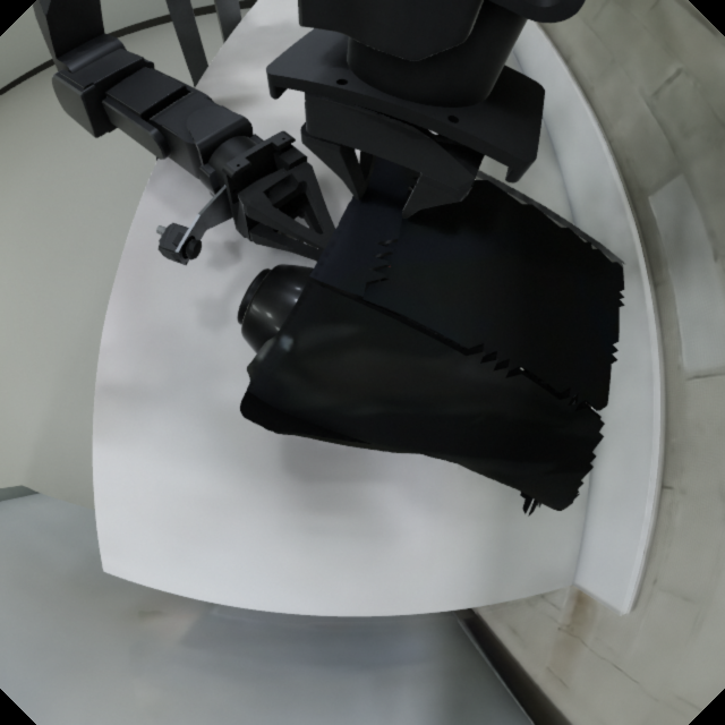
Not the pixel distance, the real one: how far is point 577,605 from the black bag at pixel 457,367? Approx. 411 millimeters
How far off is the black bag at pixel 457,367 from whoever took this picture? Approx. 187 millimeters
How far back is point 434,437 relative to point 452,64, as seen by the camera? Approx. 153 millimeters
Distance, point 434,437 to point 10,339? Approx. 1873 millimeters
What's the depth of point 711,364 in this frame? Approx. 187 millimeters
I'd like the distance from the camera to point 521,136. Approx. 90 millimeters
